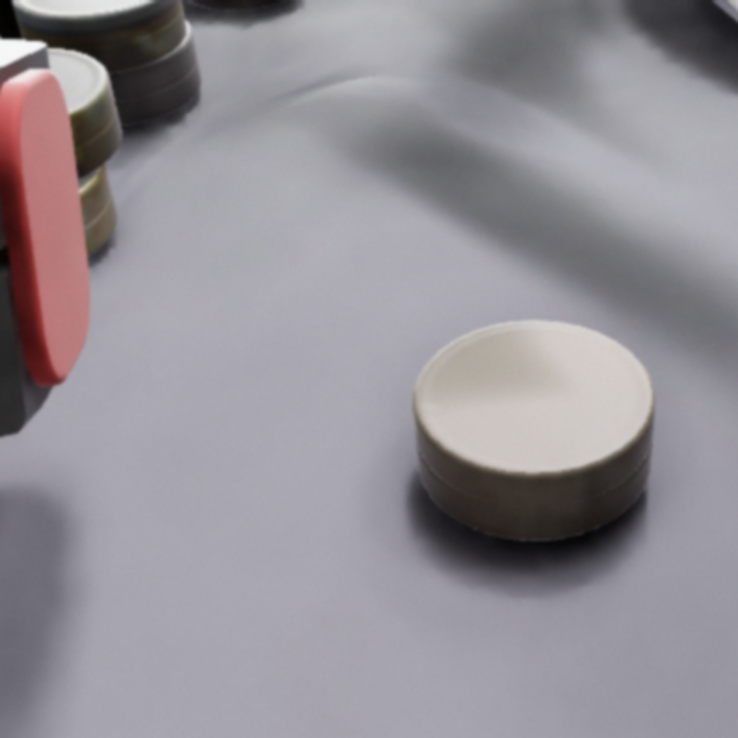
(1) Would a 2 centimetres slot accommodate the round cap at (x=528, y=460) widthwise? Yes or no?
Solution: no
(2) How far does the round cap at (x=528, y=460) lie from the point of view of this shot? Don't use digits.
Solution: sixteen centimetres
